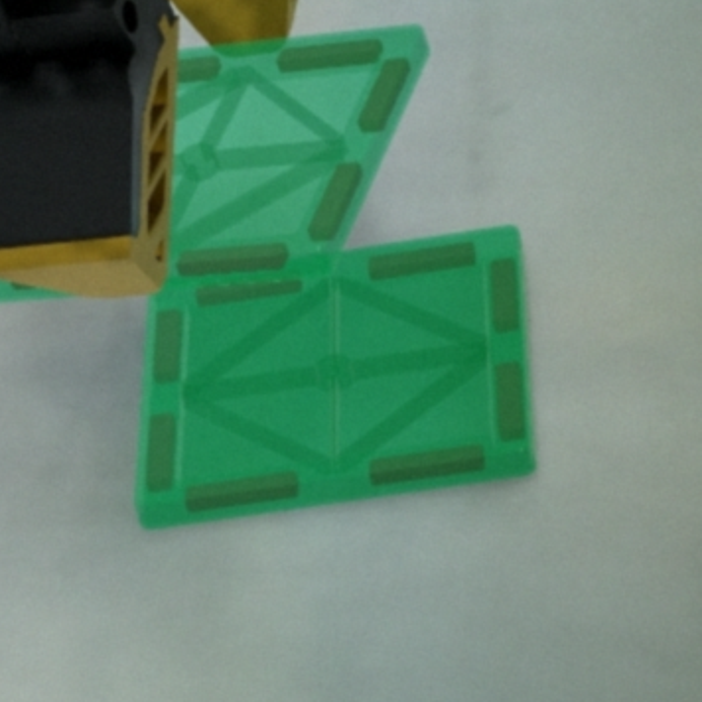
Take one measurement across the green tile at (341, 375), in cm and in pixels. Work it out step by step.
Actual span ≈ 7.5 cm
Edge pixels: (140, 404), (530, 348)
Span in the image = √((530 − 140)² + (404 − 348)²) = 394 px
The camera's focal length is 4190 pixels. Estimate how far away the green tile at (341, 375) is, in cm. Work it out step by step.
Distance from the camera = focal length × actual span ÷ span in the image = 4190 × 7.5 ÷ 394 = 79.8 cm
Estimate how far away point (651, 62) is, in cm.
87.5
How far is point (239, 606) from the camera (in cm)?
75.6
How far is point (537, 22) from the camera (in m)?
0.898
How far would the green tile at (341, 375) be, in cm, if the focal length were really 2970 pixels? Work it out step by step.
Distance from the camera = focal length × actual span ÷ span in the image = 2970 × 7.5 ÷ 394 = 56.5 cm
